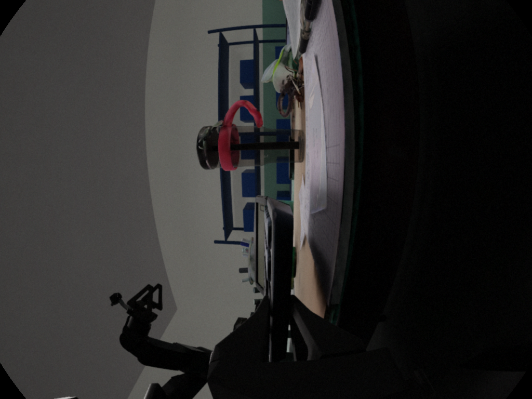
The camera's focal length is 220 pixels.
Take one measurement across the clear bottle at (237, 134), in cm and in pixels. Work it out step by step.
Real size ≈ 15.3 cm
Endpoints: (205, 138), (286, 129)
Size in pixels = sqrt((286 - 205)^2 + (138 - 129)^2) = 81 px
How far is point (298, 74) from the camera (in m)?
0.333
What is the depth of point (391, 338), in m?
1.111
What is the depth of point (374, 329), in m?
0.158
